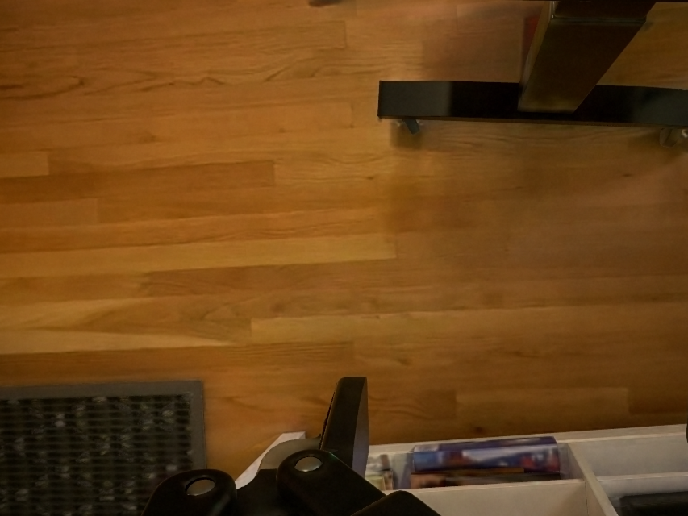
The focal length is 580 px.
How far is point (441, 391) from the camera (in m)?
1.247
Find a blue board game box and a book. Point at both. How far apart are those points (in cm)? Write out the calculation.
Blue board game box: at (508, 441), depth ≈ 106.1 cm
Book: at (428, 480), depth ≈ 102.5 cm
Gap across the image ≈ 15.7 cm
Depth gap = 106.1 − 102.5 = 3.6 cm
Total distance = √(gap across the image² + depth gap²) = √(15.7² + 3.6²) = 16.1 cm
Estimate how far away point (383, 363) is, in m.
1.258
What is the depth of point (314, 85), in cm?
126.5
